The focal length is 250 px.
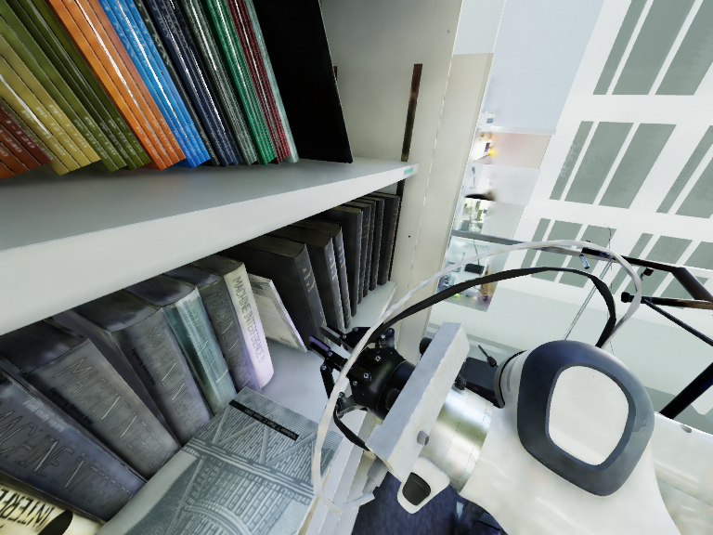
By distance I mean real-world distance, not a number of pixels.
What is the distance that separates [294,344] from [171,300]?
0.30m

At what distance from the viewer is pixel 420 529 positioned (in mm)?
1166

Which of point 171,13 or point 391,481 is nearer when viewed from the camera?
point 171,13

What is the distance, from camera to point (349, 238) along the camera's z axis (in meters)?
0.56

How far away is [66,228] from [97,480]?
289mm

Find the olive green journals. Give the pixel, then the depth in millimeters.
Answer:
(81, 118), 170 millimeters

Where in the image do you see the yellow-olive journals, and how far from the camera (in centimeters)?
[75,150], 16.9 centimeters

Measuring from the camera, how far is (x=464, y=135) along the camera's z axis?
631mm

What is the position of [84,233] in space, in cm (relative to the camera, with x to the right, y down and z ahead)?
(-9.8, -1.2, 8.8)

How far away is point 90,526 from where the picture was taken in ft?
0.78

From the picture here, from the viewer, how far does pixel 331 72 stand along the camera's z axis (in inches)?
12.69

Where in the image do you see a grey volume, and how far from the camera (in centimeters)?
(66, 459), 20.5 centimeters

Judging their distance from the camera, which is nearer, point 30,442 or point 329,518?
point 30,442

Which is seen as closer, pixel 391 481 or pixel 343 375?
pixel 343 375

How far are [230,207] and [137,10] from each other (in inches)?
7.39

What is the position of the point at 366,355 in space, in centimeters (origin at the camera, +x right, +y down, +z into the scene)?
(1.2, 11.1, 31.1)

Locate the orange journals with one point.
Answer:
(71, 19)

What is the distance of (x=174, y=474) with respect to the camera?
0.28 m

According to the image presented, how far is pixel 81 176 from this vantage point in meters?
0.18

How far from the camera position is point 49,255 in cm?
8.1

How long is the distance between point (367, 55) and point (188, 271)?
2.177 ft
